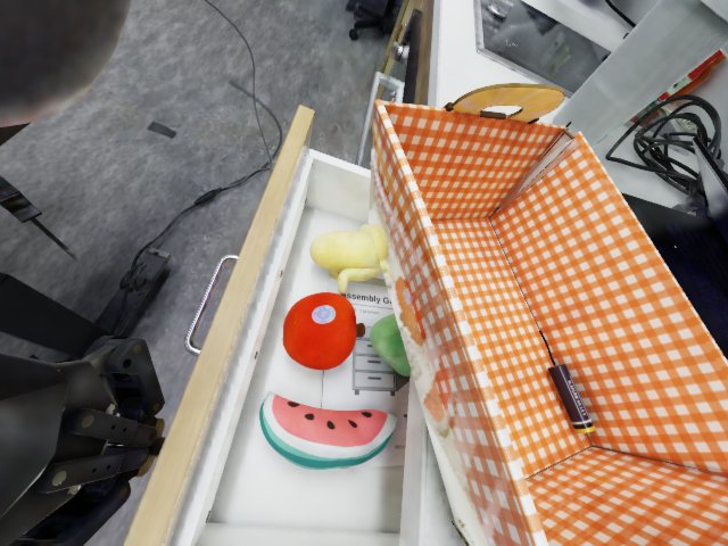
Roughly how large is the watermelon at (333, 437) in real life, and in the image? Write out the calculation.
Real size ≈ 12.1 cm
Edge pixels: (260, 425), (385, 447)
Apparent size = √((385 − 260)² + (447 − 425)²) = 127 px
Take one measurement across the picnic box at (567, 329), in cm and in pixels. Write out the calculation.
Real size ≈ 18.5 cm
Edge pixels: (412, 373), (687, 296)
Apparent size = √((687 − 412)² + (373 − 296)²) = 286 px
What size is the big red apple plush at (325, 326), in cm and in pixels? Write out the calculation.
Real size ≈ 8.2 cm
Edge pixels: (292, 359), (350, 302)
Apparent size = √((350 − 292)² + (359 − 302)²) = 81 px
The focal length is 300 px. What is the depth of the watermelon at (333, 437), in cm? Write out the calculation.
Distance from the camera = focal length × real size / apparent size = 300 × 12.1 / 127 = 28.6 cm
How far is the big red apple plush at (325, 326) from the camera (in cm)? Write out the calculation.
Distance from the camera = focal length × real size / apparent size = 300 × 8.2 / 81 = 30.4 cm
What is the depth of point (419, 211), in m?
0.147
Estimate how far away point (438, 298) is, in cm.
13.9
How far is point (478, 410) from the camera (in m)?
0.121
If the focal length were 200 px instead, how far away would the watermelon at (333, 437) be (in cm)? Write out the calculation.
Distance from the camera = focal length × real size / apparent size = 200 × 12.1 / 127 = 19.1 cm
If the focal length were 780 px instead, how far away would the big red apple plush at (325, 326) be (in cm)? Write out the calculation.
Distance from the camera = focal length × real size / apparent size = 780 × 8.2 / 81 = 79.0 cm
